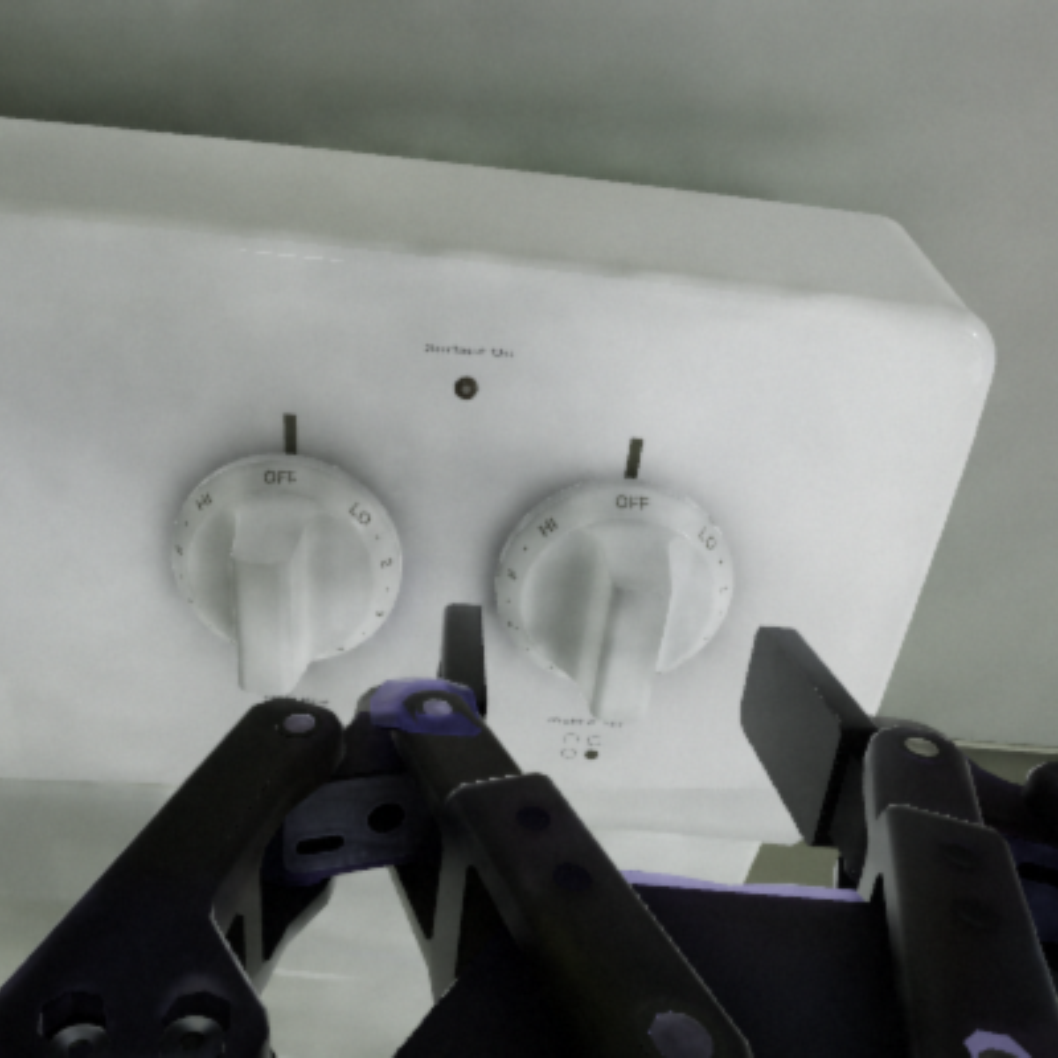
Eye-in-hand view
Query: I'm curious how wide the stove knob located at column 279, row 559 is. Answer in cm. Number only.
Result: 5.0
